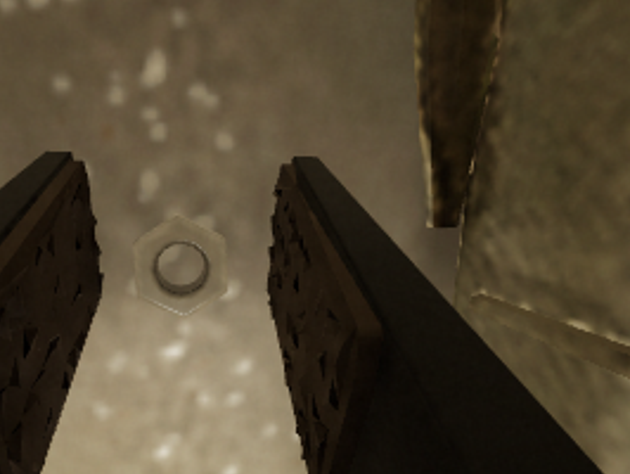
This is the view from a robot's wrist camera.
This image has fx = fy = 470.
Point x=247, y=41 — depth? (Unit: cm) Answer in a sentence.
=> Looking through the camera, point x=247, y=41 is about 8.5 cm away.
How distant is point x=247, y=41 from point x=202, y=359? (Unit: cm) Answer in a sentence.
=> The actual distance between point x=202, y=359 and point x=247, y=41 is close to 5.8 cm.
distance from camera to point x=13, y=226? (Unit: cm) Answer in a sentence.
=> Seen from the camera, point x=13, y=226 lies at a depth of 4.5 cm.
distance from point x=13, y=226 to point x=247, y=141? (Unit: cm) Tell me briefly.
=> Straight-line distance, point x=13, y=226 to point x=247, y=141: 4.8 cm.
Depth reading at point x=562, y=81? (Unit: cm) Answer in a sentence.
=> Point x=562, y=81 is at a depth of 8.0 cm.
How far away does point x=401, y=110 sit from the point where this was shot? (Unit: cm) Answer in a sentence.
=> Measured from the camera, point x=401, y=110 is 9.5 cm away.
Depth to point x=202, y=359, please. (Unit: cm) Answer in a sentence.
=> The depth of point x=202, y=359 is 8.7 cm.
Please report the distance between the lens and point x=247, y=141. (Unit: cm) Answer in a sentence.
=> The range from the camera to point x=247, y=141 is 8.6 cm.
